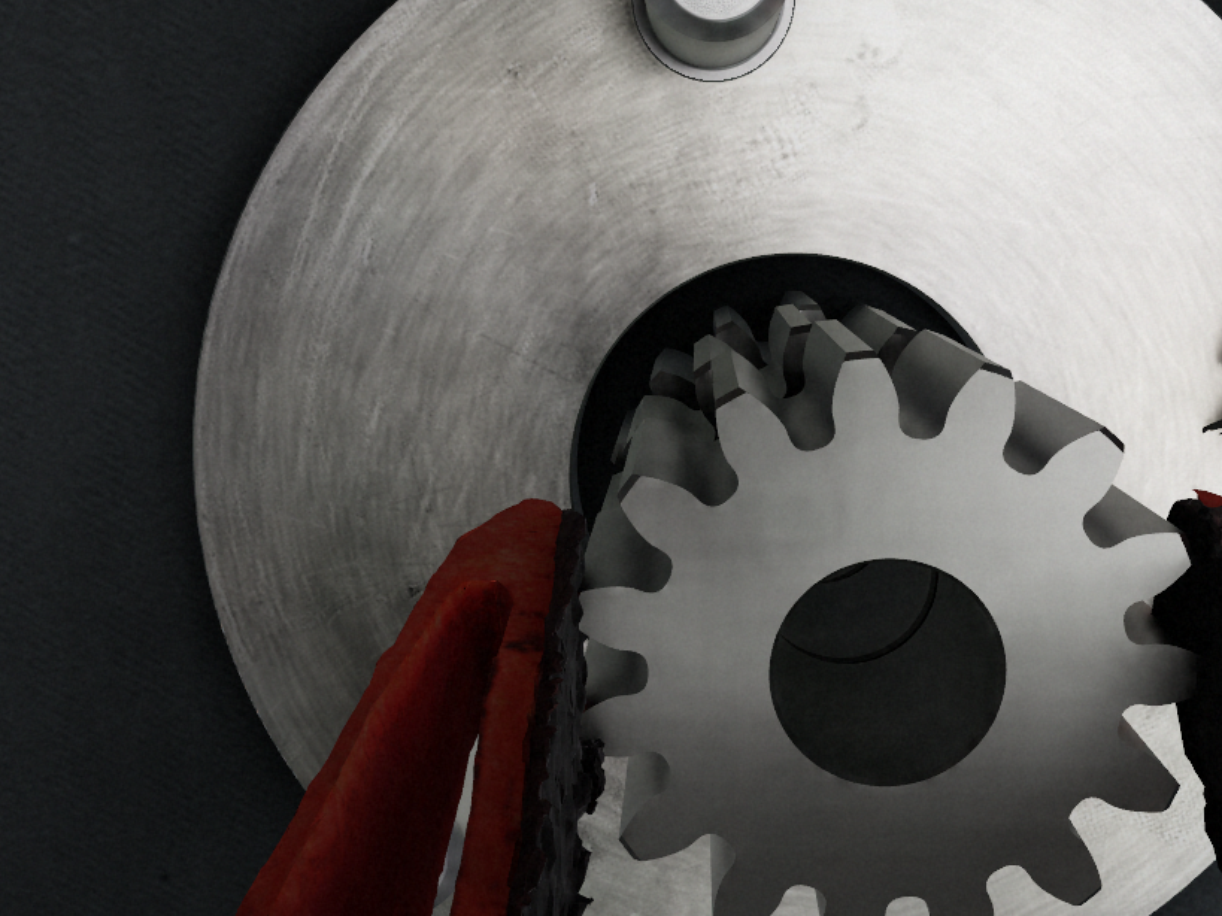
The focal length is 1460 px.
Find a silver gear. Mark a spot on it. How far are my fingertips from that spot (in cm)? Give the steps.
Where the fingertips would meet: pixel (865, 570), depth ≈ 10.8 cm
Silver gear: pixel (1013, 606), depth ≈ 9.4 cm
Forward = object depth - fingertip depth = 9.4 - 10.8 = -1.4 cm
Right of the fingertips ≈ 0.8 cm
Down from the fingertips ≈ 0.1 cm
Straight-line distance = sqrt(forward^2 + right^2 + down^2) = sqrt((-1.4)^2 + 0.8^2 + 0.1^2) = 1.6 cm
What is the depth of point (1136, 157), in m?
0.161
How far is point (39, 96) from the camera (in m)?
0.168
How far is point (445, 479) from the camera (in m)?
0.167
